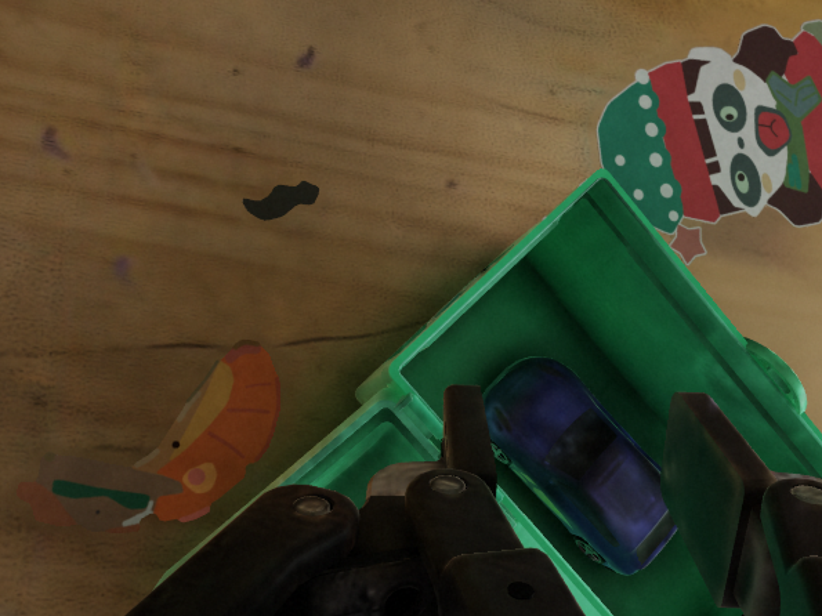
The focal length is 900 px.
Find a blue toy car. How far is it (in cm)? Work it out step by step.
Location: (532, 438)
Edge pixels: (498, 375), (661, 550)
Size in the image = sqrt((661 - 498)**2 + (550 - 375)**2) = 239 px
Real size ~ 6.9 cm
Depth = focal length * real size / size in the image = 900 * 6.9 / 239 = 26.0 cm
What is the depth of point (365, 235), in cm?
26.5
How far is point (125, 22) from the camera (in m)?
0.25
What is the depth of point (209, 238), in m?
0.25
